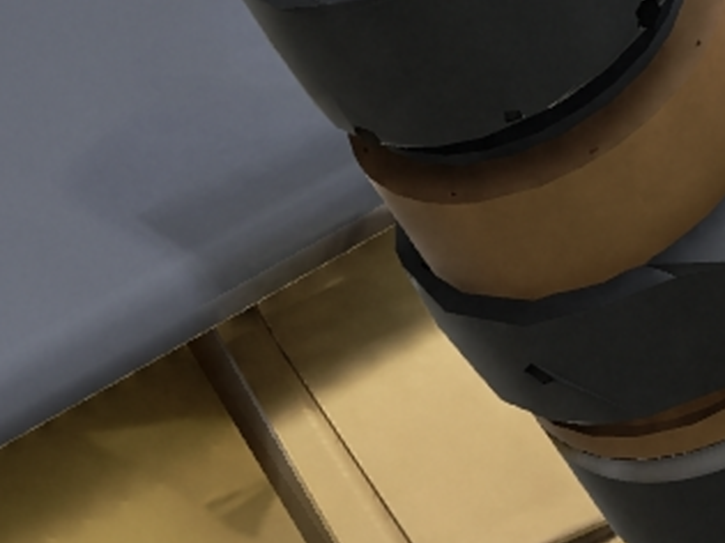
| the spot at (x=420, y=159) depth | 429 mm |
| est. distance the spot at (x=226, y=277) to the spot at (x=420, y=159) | 190 mm |
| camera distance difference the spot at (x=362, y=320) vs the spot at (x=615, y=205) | 225 mm |
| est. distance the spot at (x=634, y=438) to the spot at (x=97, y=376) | 173 mm |
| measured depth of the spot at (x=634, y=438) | 458 mm |
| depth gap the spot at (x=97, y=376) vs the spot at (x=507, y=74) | 196 mm |
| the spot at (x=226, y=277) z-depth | 614 mm |
